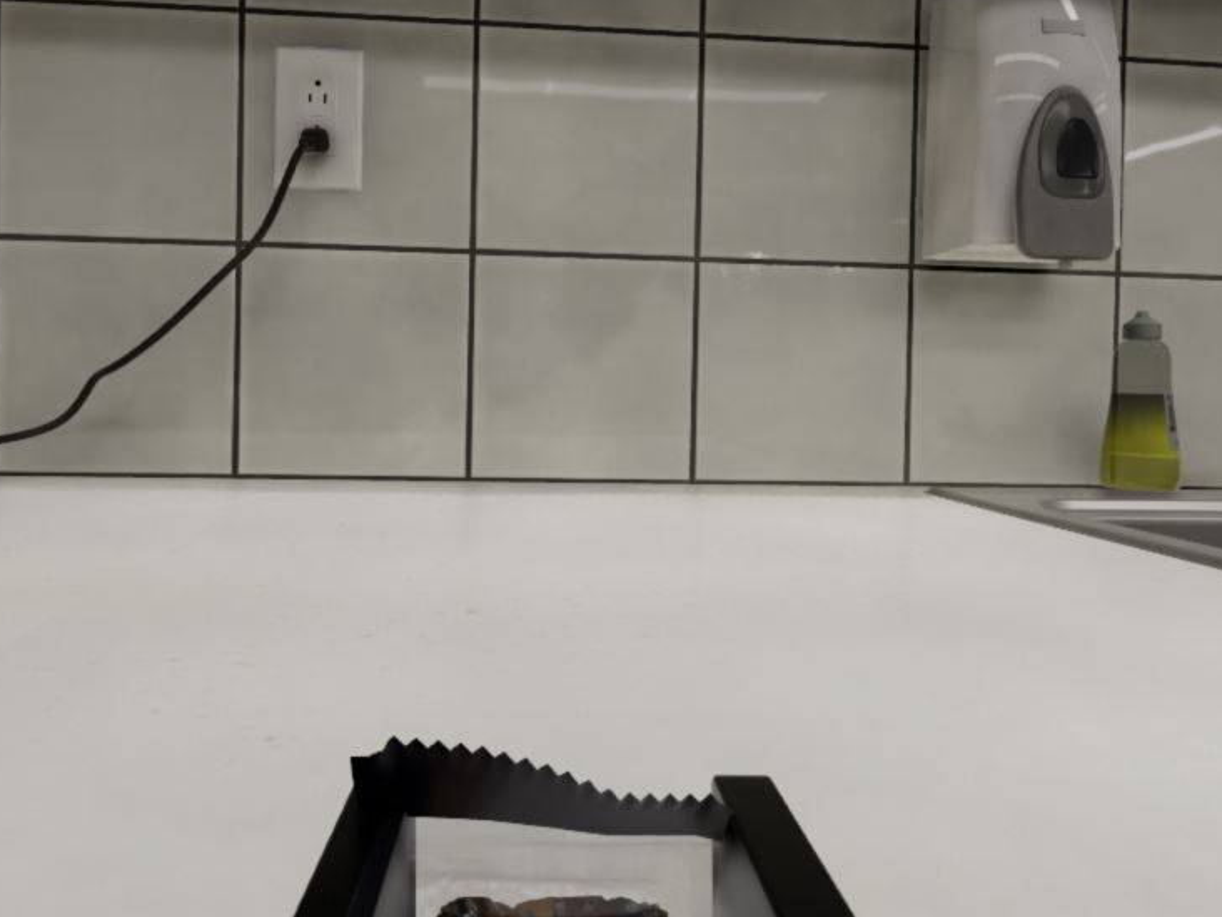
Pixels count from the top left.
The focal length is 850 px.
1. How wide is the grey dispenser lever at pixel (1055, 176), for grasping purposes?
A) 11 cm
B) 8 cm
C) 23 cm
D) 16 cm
B
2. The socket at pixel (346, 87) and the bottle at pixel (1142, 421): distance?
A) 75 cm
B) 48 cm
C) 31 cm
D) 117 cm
A
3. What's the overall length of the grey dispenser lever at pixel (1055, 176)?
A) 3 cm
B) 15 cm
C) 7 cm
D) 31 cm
B
